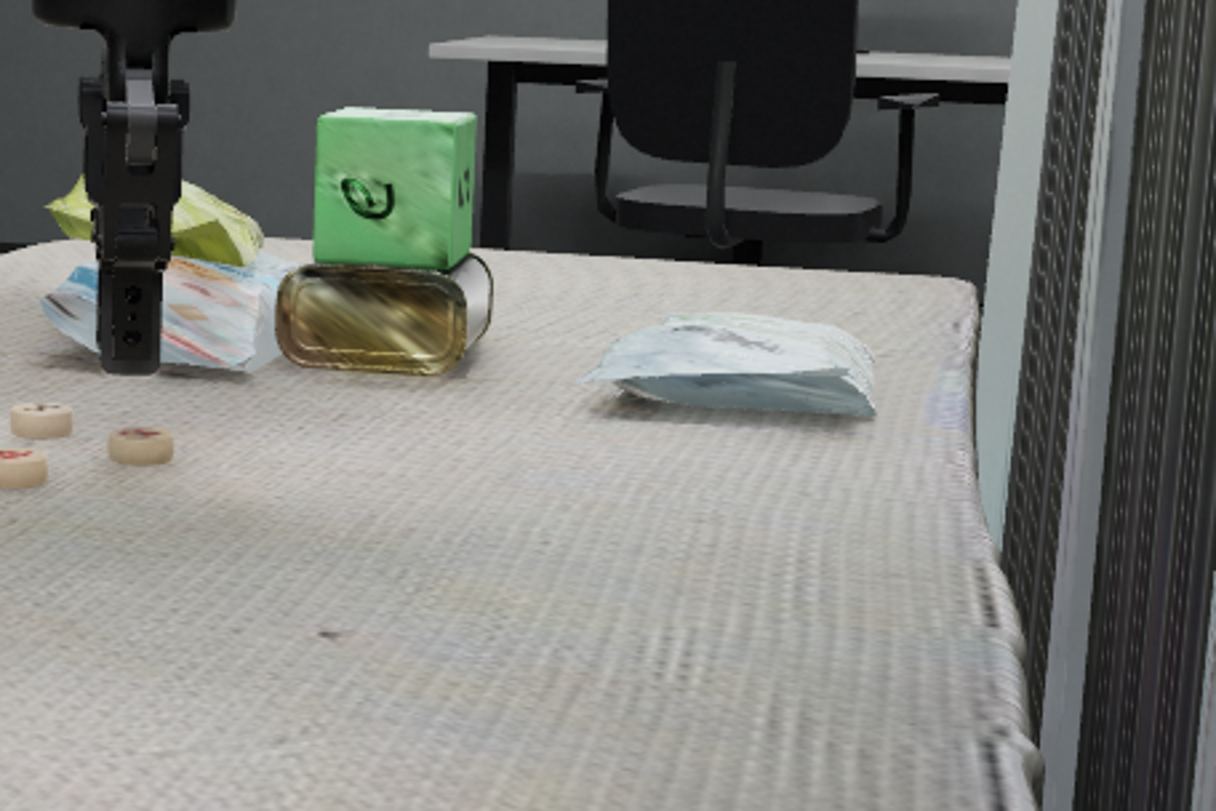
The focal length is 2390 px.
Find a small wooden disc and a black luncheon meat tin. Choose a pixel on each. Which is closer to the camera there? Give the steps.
Small wooden disc: pixel (145, 441), depth ≈ 89.5 cm
Black luncheon meat tin: pixel (340, 329), depth ≈ 112.0 cm
Comparison: 89.5 < 112.0
Answer: small wooden disc
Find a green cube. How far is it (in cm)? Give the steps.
Position in the image: (385, 188)
Edge pixels: (390, 266), (397, 109)
Size in the image = sqrt((397 - 390)^2 + (266 - 109)^2) = 157 px
Real size ≈ 7.6 cm
Distance from the camera = focal length * real size / size in the image = 2390 * 7.6 / 157 = 115.7 cm
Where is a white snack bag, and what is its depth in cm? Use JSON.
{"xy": [841, 361], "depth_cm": 107.6}
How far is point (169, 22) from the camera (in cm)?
84.5
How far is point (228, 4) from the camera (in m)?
0.864
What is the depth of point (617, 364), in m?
1.049
